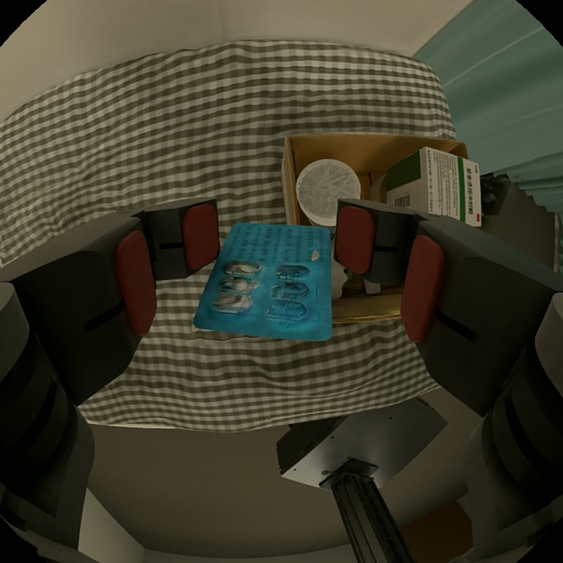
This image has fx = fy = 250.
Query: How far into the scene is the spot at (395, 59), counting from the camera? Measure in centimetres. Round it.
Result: 25 cm.
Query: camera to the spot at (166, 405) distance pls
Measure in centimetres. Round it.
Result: 31 cm.
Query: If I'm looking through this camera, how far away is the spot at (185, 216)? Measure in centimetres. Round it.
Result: 12 cm.
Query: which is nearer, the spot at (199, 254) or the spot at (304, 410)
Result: The spot at (199, 254).
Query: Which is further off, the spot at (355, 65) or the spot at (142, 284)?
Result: The spot at (355, 65).
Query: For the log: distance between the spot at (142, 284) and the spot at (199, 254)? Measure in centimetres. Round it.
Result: 5 cm.
